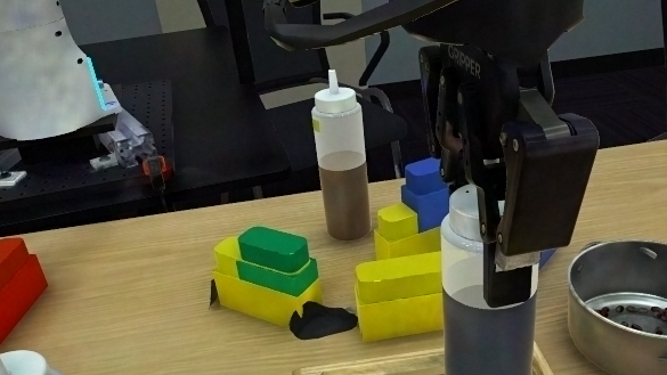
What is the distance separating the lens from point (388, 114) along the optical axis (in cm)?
179.6

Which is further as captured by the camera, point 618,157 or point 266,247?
point 618,157

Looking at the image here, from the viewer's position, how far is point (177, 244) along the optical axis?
0.67 metres

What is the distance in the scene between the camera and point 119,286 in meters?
0.61

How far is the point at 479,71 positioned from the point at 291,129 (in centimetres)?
153.7

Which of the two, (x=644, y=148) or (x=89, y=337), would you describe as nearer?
(x=89, y=337)

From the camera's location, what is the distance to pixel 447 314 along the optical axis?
312mm

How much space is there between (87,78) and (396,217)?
53.9 centimetres

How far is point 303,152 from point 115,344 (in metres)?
1.14

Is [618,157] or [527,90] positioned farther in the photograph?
[618,157]

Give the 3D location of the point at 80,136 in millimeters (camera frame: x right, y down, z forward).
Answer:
(-348, -70, 865)

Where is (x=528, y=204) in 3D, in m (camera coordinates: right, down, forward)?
(0.071, 0.006, 0.219)

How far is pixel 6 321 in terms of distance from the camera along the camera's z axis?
1.821 ft

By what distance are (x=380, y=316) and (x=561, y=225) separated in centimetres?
27.4

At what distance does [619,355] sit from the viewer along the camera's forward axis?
41.1 cm

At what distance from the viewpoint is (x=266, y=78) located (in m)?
2.08

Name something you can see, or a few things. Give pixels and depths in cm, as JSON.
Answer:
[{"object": "sauce bottle", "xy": [343, 155], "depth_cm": 59.0}, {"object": "yellow toy block", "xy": [269, 306], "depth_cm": 52.1}, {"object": "green toy block", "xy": [267, 239], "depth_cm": 50.6}, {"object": "metal pot", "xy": [641, 267], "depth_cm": 49.3}]

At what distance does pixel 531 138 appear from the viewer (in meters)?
0.20
